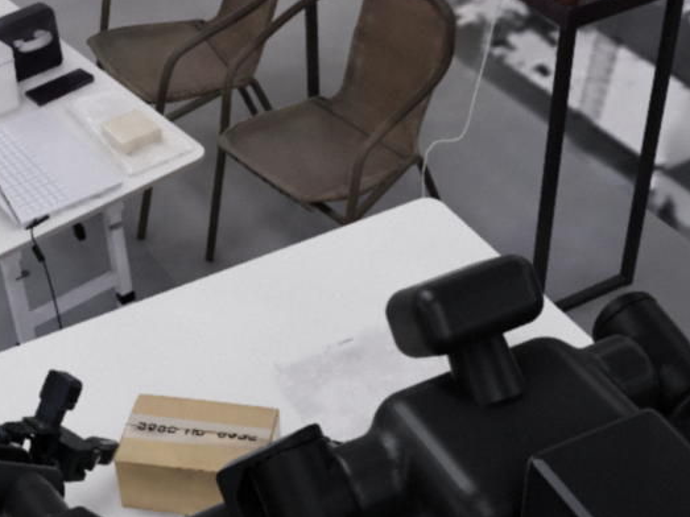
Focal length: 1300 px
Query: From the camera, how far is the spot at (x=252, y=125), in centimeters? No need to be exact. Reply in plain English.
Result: Somewhere near 342 cm.
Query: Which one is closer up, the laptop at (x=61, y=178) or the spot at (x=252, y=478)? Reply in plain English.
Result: The spot at (x=252, y=478) sits closer.
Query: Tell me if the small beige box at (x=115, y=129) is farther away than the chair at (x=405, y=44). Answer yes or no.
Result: No
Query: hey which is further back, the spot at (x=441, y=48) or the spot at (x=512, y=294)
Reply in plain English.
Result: The spot at (x=441, y=48) is further away.
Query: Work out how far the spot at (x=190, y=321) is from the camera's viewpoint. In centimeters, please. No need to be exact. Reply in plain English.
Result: I'd estimate 227 cm.
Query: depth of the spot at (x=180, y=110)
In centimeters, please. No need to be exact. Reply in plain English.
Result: About 354 cm.
